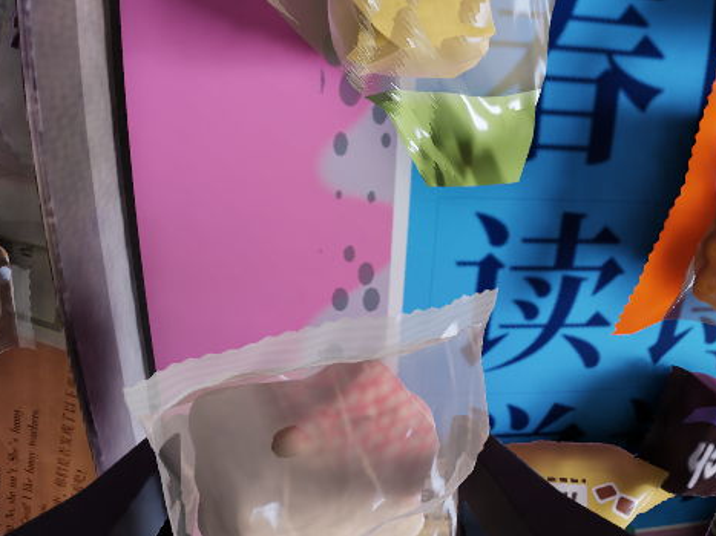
The 3D distance between the clear packet near (304,510) and the spot at (220,42) comes to 3 inches.
The segment joining the spot at (117,530) and the spot at (575,519) has a length of 2 inches.
The front-to-back separation from the clear packet near (304,510) back to the spot at (641,100) is 2 inches.
The spot at (575,519) and the spot at (637,170) differ in depth, and the closer of them is the spot at (575,519).
